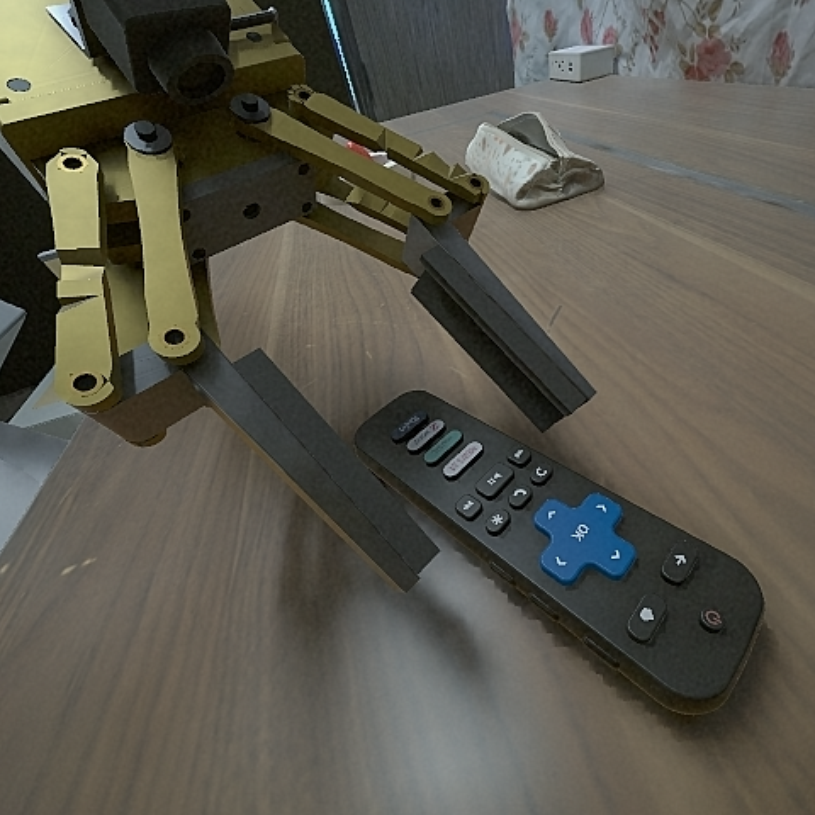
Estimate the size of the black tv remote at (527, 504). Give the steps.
True span ≈ 13.7 cm
Opposite edges: (389, 402), (745, 666)
Span in pixels = √((745 - 389)² + (666 - 402)²) = 443 px
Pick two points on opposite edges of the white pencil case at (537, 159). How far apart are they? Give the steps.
True span ≈ 7.9 cm
Opposite edges: (500, 200), (560, 135)
Span in pixels = √((560 - 500)² + (200 - 135)²) = 88 px
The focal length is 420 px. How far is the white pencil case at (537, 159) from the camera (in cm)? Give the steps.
Distance from the camera = focal length · true span / span in pixels = 420 · 7.9 / 88 = 37.7 cm
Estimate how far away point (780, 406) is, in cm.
16.2
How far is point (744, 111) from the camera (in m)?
0.467
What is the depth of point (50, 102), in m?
0.100
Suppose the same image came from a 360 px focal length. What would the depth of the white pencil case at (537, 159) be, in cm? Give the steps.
Distance from the camera = focal length · true span / span in pixels = 360 · 7.9 / 88 = 32.3 cm
